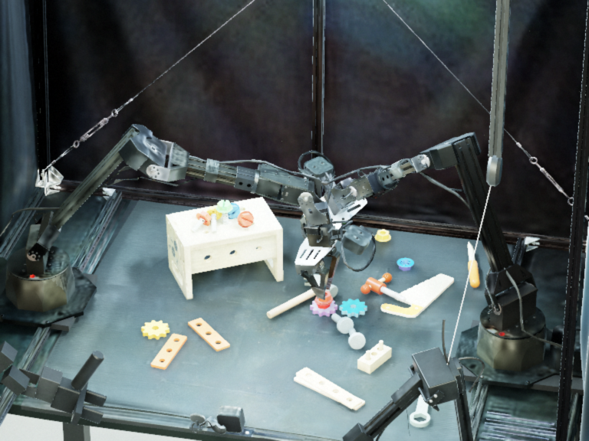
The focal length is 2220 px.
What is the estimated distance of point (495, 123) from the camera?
11.401ft

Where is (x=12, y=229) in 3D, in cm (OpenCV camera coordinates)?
(-58.5, 1.8, 460.6)

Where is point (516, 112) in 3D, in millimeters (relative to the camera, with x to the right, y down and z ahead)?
(446, -216, 4453)

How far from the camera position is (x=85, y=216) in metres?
4.69

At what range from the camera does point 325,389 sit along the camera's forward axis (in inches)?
163.34

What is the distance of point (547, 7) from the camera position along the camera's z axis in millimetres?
4315

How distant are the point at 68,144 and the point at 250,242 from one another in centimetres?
55.1

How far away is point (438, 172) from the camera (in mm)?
4567

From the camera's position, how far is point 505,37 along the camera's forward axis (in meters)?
3.39

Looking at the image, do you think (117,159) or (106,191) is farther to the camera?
(106,191)

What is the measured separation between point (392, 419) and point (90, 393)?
23.42 inches

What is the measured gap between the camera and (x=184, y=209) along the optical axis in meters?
4.71

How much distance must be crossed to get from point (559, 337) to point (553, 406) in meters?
0.14

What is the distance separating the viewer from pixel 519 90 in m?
4.42

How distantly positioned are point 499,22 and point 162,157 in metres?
1.02

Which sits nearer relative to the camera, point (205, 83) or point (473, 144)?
point (473, 144)

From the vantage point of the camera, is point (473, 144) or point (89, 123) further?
point (89, 123)
